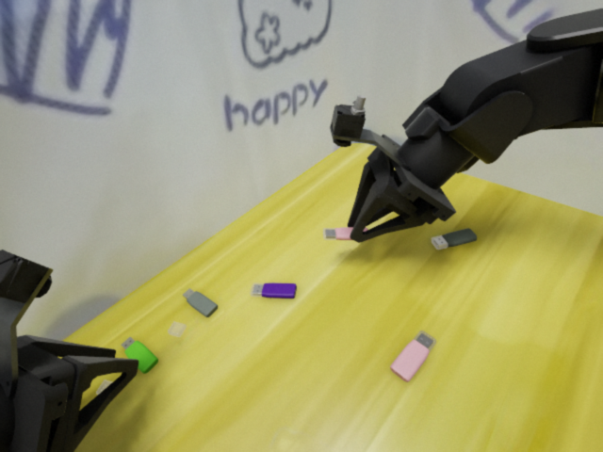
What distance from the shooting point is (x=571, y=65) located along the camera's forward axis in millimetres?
240

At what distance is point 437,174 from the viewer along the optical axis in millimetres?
297

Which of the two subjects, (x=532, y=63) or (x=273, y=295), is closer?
(x=532, y=63)

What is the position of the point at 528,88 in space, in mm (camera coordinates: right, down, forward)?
(176, -107, 250)

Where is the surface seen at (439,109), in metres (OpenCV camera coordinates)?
(0.136, -0.114, 0.316)

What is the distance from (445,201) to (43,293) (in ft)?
1.082

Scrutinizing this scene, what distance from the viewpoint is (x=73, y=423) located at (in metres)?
0.223

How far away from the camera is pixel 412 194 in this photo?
283 mm

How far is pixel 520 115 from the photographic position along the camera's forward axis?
0.836 feet

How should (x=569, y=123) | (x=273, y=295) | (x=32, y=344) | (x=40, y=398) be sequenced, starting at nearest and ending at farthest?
(x=40, y=398) < (x=32, y=344) < (x=569, y=123) < (x=273, y=295)

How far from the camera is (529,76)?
24.5 centimetres

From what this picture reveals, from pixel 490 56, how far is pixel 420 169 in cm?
11.0

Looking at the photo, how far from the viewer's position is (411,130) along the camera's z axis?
11.78 inches

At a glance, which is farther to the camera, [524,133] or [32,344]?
[524,133]

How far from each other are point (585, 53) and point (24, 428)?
45.1cm

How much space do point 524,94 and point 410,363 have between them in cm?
24.7

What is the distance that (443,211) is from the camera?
0.296 metres
